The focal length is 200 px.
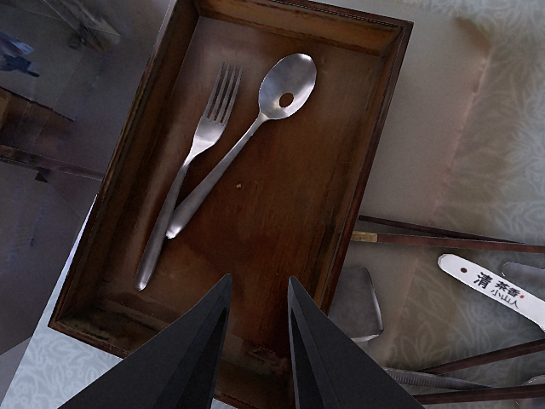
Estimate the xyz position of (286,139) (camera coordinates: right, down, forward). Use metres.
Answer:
(0.012, -0.054, 0.162)

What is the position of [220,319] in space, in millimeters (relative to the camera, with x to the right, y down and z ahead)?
(-24, 53, 90)

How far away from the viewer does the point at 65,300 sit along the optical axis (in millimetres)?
139

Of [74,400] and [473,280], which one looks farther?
[473,280]

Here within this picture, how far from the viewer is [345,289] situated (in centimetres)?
15.3

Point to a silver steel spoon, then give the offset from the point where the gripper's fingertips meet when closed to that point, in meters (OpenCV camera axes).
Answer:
[296, 77], offset (0.027, -0.148, 0.056)

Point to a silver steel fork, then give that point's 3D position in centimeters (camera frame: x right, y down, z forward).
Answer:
(207, 131), at (-5.6, -6.2, 16.8)

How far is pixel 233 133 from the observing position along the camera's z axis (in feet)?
0.545

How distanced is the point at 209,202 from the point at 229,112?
0.254ft

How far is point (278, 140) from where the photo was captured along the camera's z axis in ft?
0.534

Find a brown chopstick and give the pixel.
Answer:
[481, 360]

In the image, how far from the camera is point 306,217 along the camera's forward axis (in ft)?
0.510

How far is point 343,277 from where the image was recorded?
15.4 centimetres

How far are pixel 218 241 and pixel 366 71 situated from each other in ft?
0.610

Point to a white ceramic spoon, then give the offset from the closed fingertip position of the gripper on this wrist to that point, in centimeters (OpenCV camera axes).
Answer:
[465,273], offset (14.6, 0.7, 3.5)

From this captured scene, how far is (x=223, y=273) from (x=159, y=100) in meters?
0.153

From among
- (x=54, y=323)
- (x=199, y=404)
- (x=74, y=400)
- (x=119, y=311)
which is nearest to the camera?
(x=74, y=400)

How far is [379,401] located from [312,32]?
0.218 metres

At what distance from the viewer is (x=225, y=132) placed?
167 millimetres

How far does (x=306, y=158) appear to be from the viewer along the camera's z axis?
16.0cm

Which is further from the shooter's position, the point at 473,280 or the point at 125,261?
the point at 125,261
